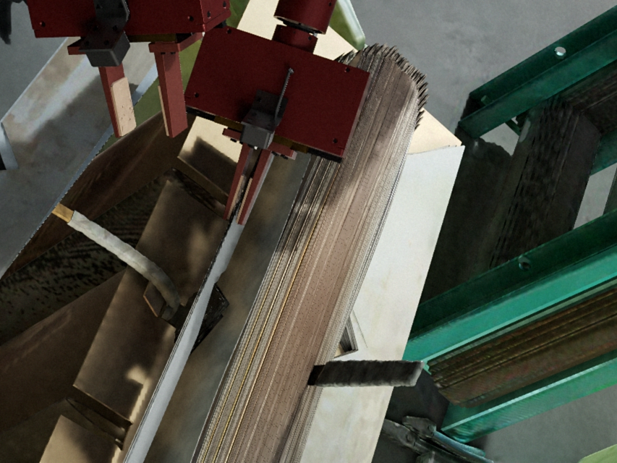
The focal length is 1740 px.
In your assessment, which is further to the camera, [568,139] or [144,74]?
[568,139]

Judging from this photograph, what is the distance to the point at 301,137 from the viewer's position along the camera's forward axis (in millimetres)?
1437

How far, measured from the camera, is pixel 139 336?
1.475 metres

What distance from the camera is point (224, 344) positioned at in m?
1.434

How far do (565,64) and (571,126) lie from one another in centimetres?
9.4

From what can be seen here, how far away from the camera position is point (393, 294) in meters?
1.665

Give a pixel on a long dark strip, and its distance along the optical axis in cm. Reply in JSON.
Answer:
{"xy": [385, 377], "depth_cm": 134.3}

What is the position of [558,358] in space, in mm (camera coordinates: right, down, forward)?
(324, 165, 2255)

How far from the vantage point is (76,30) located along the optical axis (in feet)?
4.097

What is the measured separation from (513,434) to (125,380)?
122.7cm

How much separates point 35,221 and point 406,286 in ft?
1.408

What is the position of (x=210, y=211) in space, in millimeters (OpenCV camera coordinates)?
(-89, -18, 1575)

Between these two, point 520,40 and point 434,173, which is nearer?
point 434,173

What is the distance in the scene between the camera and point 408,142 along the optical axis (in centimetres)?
163.9

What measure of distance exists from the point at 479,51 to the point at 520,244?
516 millimetres

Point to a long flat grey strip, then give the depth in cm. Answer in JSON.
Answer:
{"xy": [163, 399], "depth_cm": 138.0}

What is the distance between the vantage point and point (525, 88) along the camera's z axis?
2651mm

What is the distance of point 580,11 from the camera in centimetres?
308.1

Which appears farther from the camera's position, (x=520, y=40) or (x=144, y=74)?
(x=520, y=40)
